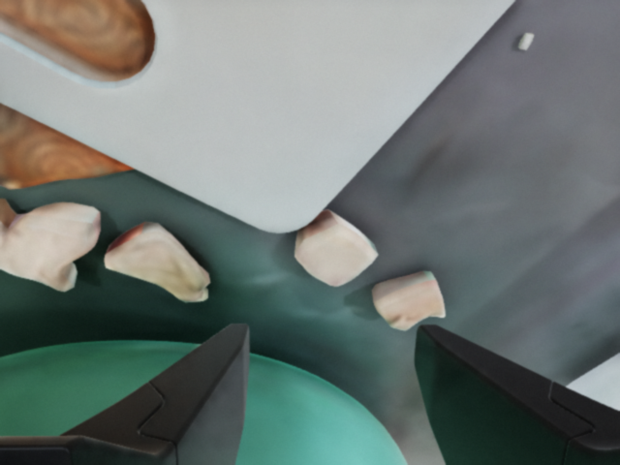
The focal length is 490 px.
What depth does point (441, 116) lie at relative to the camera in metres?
0.140

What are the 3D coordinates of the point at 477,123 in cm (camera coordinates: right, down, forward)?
(4.9, -3.2, 14.2)

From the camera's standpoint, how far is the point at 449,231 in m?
0.170

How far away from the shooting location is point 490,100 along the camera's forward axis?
13.7 centimetres

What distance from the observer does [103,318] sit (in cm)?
19.1

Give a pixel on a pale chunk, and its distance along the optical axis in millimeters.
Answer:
(339, 244), 156 millimeters

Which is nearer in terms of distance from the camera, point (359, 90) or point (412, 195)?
point (359, 90)

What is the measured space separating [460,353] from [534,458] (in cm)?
2.5

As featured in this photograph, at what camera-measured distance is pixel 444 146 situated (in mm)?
147

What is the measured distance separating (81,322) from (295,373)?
87mm

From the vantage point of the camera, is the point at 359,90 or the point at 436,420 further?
the point at 359,90

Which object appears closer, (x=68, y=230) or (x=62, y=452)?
(x=62, y=452)

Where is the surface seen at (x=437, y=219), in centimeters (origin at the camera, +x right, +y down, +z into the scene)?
(4.4, -0.4, 16.6)

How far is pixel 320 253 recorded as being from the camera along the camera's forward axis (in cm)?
15.8

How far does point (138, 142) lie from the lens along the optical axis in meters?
0.131

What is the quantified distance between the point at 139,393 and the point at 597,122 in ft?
0.472

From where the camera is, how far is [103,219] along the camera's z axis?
15.8cm

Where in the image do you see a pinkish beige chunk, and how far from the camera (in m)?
[408,295], 0.176 m

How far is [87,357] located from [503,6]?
16.1 centimetres
